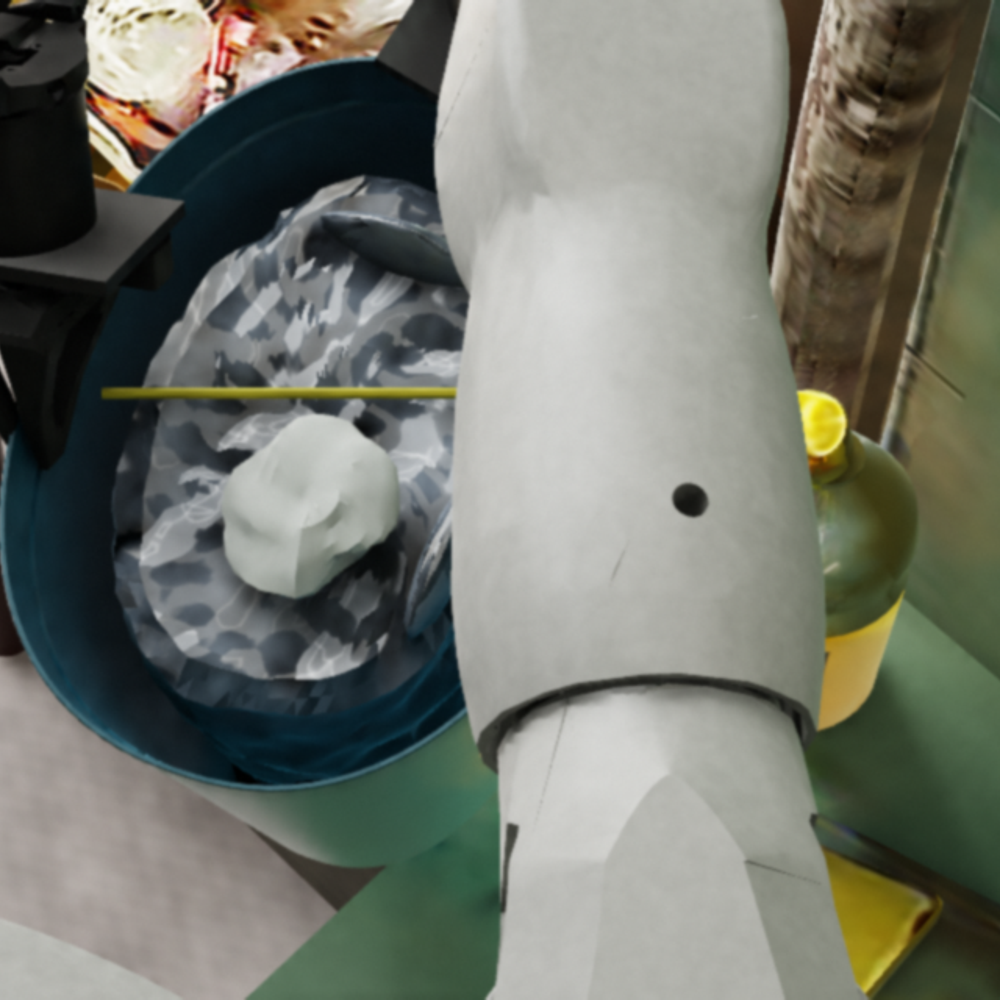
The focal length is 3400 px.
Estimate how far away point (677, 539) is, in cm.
92.1
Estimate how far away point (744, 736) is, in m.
0.91
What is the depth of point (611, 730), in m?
0.91
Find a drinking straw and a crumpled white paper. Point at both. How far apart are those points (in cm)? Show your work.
Drinking straw: at (410, 394), depth ≈ 126.0 cm
Crumpled white paper: at (288, 544), depth ≈ 122.1 cm
Offset across the image ≈ 7.0 cm
Depth offset = 126.0 − 122.1 = 3.9 cm
Total distance = √(offset across the image² + depth offset²) = √(7.0² + 3.9²) = 8.0 cm
